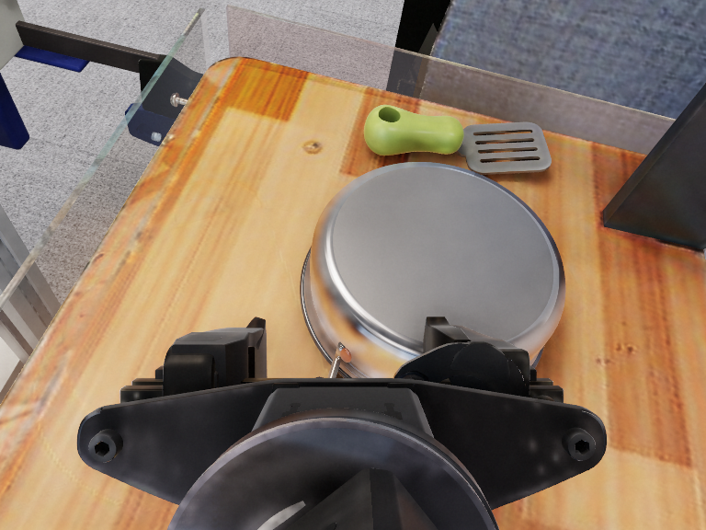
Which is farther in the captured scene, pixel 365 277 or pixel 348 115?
pixel 348 115

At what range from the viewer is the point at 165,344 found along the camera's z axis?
0.20 meters

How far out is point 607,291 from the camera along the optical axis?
0.23 metres

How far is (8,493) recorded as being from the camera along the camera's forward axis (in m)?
0.16

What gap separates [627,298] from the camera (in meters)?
0.23

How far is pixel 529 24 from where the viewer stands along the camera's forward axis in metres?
0.28

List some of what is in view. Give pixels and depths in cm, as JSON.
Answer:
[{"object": "spatula", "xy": [385, 138], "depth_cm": 25.1}]

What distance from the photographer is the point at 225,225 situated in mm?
228

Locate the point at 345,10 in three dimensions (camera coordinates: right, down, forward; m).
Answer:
(-0.019, -0.602, 1.302)

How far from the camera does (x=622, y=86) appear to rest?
299 millimetres

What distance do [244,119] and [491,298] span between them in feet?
0.50

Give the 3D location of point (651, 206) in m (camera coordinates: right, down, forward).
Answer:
(0.130, -0.025, 0.239)

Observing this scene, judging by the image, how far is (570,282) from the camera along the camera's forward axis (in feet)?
0.77

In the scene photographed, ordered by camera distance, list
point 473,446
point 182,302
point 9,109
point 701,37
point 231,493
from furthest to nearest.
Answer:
1. point 9,109
2. point 701,37
3. point 182,302
4. point 473,446
5. point 231,493

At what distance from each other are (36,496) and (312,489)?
0.465 ft

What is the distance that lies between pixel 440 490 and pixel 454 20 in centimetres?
28.1

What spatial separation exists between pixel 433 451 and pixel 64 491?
0.15 meters

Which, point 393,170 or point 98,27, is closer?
point 393,170
